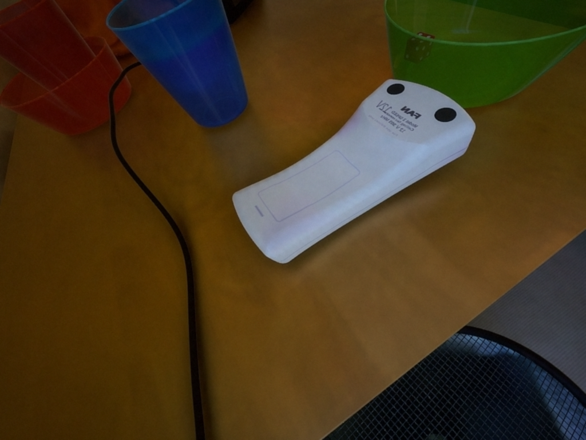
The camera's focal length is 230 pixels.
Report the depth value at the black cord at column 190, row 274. I'd say 13.9 centimeters.
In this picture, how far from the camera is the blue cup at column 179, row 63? It's about 15.2 centimeters away.
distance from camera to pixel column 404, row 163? 11.5 centimeters from the camera.
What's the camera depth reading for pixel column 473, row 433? Estimated at 36.8 centimeters.
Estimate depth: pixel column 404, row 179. I'd estimate 12.3 centimeters.
